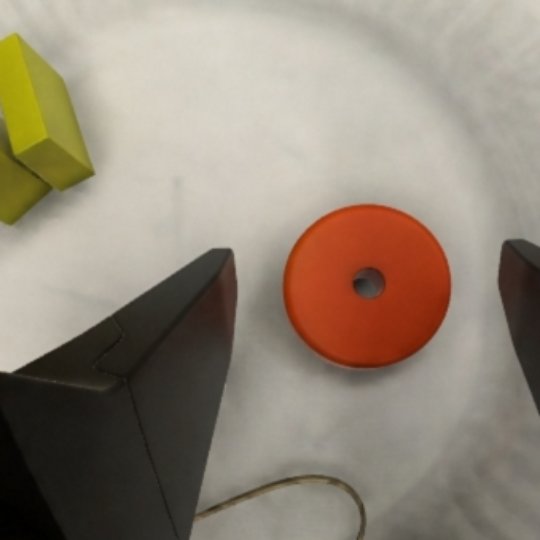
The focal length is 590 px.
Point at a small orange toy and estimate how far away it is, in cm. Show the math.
Location: (344, 246)
Endpoints: (281, 286), (450, 286)
Size in the image = 450 - 281 = 169 px
True size: about 3.7 cm
Depth = focal length * true size / size in the image = 590 * 3.7 / 169 = 12.9 cm
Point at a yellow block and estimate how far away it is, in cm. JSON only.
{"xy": [43, 112], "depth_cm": 12.1}
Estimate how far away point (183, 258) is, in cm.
13.8
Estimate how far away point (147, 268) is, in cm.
13.8
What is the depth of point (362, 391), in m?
0.130
